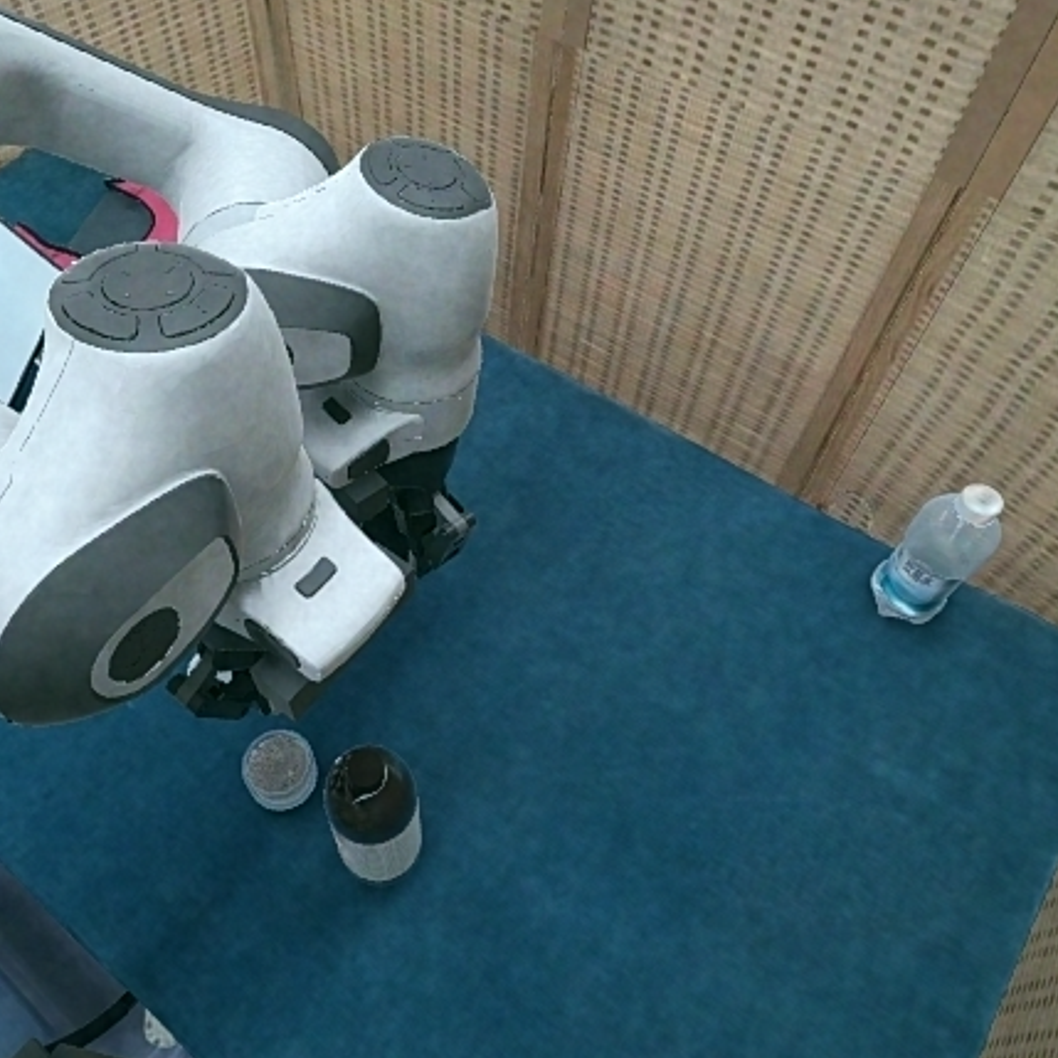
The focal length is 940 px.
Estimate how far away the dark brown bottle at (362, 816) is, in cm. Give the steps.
True size ≈ 6.0 cm
Edges: (330, 821), (419, 809)
Size in the image = √((419 - 330)² + (821 - 809)²) = 90 px
Depth = focal length × true size / size in the image = 940 × 6.0 / 90 = 62.7 cm
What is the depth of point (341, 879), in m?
0.741
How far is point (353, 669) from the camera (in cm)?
84.2
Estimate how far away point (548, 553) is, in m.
0.904
